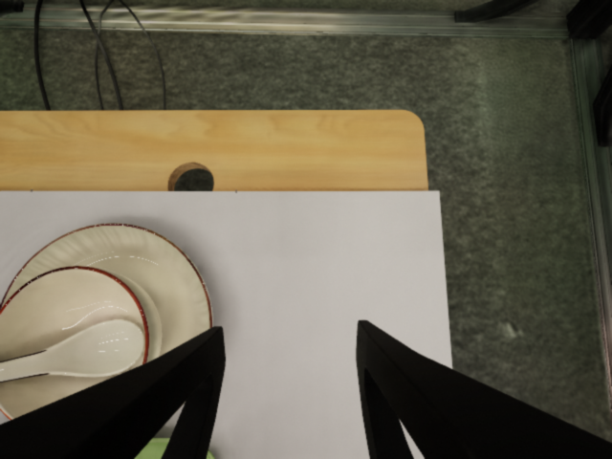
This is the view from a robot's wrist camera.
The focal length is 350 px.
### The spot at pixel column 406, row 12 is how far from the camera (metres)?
roughly 1.074 m

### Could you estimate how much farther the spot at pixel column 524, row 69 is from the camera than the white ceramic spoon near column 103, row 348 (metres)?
roughly 0.760 m

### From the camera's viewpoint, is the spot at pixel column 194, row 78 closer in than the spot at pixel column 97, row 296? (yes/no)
no

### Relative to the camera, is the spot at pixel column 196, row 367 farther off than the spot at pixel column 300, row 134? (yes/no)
no

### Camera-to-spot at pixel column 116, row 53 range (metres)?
roughly 1.078 m

